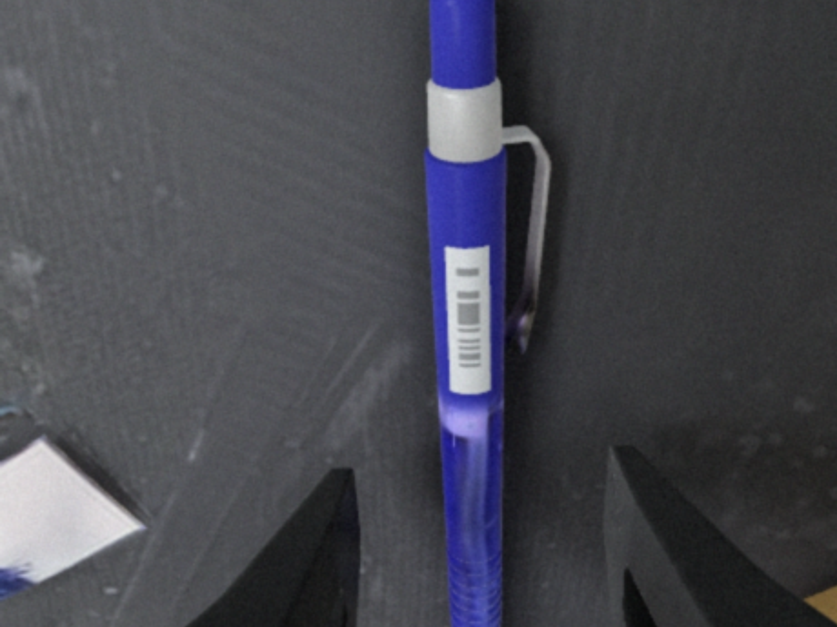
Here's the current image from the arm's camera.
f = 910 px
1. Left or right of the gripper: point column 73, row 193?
Left
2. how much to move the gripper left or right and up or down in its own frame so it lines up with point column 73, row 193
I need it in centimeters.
Left by 4.7 centimeters, up by 3.8 centimeters
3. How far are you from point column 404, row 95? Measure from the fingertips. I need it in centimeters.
Approximately 5.1 centimeters
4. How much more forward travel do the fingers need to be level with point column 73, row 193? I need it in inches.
Approximately 0.4 inches
